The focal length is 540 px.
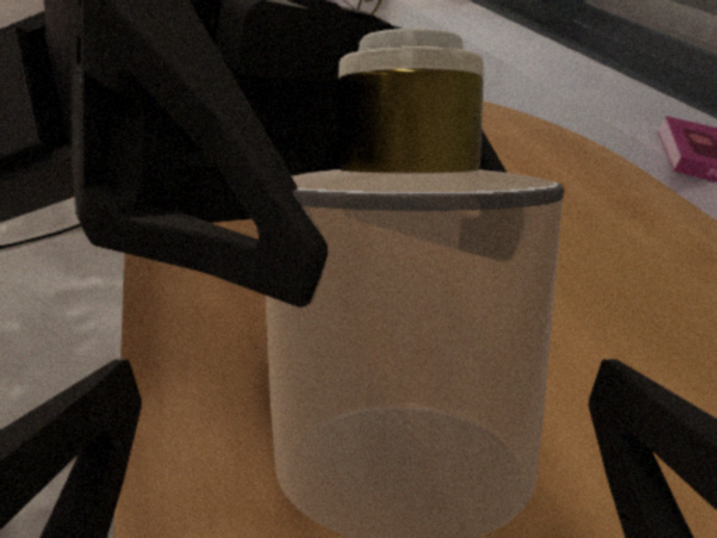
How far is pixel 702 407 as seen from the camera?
0.31 m

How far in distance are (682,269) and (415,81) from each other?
410 mm

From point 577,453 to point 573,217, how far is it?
25.6cm

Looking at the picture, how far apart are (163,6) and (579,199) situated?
1.506 ft

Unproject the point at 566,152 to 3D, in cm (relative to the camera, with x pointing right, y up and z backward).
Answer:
(23.0, 12.9, -59.2)

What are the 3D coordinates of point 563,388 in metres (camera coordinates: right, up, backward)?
(0.116, -0.068, -0.303)

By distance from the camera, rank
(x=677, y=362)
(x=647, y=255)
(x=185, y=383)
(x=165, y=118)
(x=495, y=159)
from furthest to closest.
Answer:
(x=647, y=255)
(x=677, y=362)
(x=185, y=383)
(x=495, y=159)
(x=165, y=118)

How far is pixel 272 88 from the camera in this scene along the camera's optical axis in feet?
0.60

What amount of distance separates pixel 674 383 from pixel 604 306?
2.73 inches

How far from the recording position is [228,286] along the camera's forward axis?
1.075 ft

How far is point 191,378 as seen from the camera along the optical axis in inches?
10.55

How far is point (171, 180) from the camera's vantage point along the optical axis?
138 millimetres

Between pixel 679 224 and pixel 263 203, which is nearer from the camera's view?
pixel 263 203

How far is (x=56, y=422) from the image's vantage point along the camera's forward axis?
88 mm

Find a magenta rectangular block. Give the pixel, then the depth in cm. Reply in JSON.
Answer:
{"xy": [695, 150], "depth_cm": 76.7}

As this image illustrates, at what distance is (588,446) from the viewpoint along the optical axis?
274 mm

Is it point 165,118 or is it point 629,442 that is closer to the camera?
point 629,442

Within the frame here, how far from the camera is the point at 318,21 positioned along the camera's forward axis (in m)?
0.15
